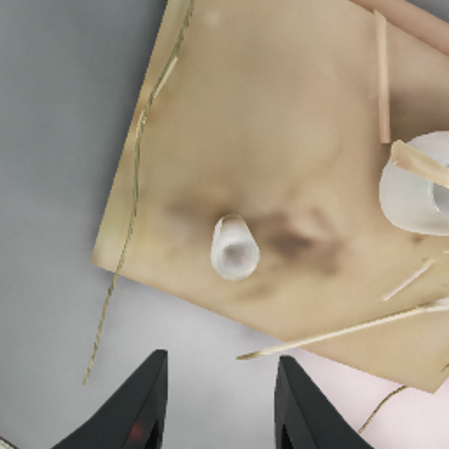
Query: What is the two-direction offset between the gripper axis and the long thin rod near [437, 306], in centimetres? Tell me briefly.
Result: Move 8.6 centimetres right and 3.5 centimetres down.
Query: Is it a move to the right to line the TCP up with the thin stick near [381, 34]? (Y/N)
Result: Y
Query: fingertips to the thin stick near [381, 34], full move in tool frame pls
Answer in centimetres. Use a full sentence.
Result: Move the gripper 5.1 centimetres right, 6.8 centimetres up and 8.2 centimetres forward.
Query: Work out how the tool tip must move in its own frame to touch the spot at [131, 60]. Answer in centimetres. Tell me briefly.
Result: You'd move 3.4 centimetres left, 5.9 centimetres up and 9.6 centimetres forward.
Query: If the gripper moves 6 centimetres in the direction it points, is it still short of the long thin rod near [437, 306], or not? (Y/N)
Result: Y
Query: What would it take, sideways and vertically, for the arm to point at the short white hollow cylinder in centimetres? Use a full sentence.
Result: Aiming the tool tip at the short white hollow cylinder without moving forward requires 0.1 centimetres right and 1.0 centimetres up.
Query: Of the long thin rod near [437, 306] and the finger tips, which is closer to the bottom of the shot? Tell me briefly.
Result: The finger tips are nearer the bottom of the shot than the long thin rod near [437, 306].
